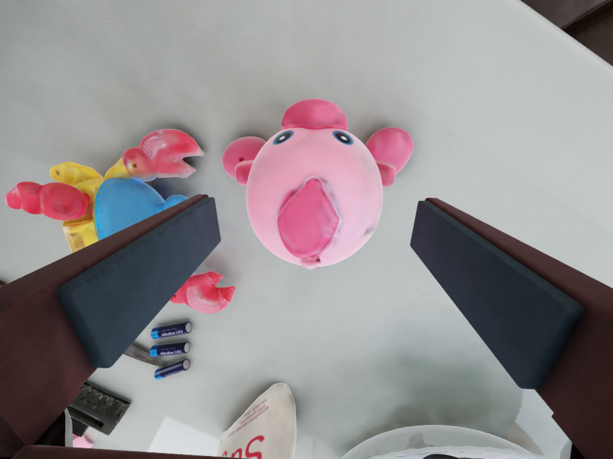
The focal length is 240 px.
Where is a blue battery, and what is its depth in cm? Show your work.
Location: (172, 351)
Edge pixels: (149, 351), (190, 347)
Span in the image = √((190 − 149)² + (351 − 347)²) = 41 px
Actual span ≈ 5.1 cm
Distance from the camera = focal length × actual span ÷ span in the image = 240 × 5.1 ÷ 41 = 29.9 cm
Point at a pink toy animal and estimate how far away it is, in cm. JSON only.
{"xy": [319, 177], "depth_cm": 8.2}
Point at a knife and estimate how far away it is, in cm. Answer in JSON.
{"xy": [144, 356], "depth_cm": 31.9}
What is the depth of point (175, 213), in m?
0.074
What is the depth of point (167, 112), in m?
0.222
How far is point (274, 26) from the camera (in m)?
0.194
